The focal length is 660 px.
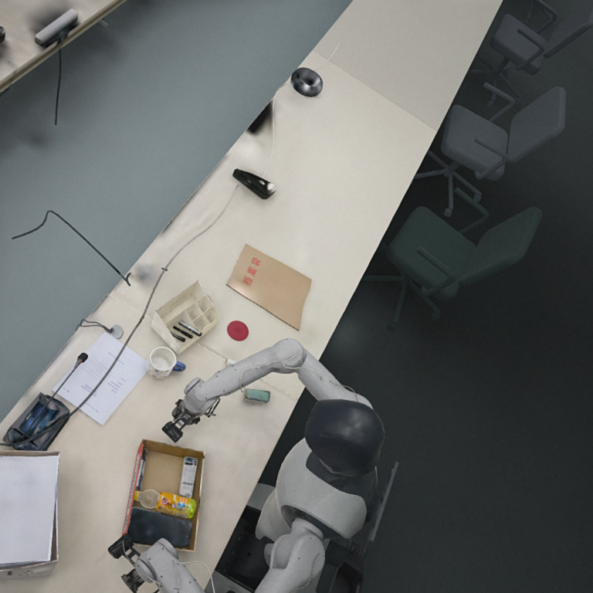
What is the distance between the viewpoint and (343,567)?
9.386ft

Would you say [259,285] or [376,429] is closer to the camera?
[376,429]

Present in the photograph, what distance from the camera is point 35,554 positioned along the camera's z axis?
6.095ft

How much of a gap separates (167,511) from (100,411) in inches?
16.61

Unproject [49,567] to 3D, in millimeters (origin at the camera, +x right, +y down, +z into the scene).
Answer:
(-716, 787, 1928)

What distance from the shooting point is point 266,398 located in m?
2.579

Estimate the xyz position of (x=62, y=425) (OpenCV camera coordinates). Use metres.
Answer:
(-0.797, 0.438, 2.266)

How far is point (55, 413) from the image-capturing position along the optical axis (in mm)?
2255

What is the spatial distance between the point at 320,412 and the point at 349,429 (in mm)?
100

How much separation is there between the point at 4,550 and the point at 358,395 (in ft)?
3.691

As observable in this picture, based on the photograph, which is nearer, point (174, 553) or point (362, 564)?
point (174, 553)

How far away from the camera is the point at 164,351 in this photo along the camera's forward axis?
2.490m

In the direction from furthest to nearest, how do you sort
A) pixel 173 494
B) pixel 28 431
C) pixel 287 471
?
pixel 173 494
pixel 28 431
pixel 287 471

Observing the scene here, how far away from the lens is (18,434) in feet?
7.091

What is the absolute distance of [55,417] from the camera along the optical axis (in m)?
2.254

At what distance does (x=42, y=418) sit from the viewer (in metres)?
2.212

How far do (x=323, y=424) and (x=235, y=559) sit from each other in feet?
4.598
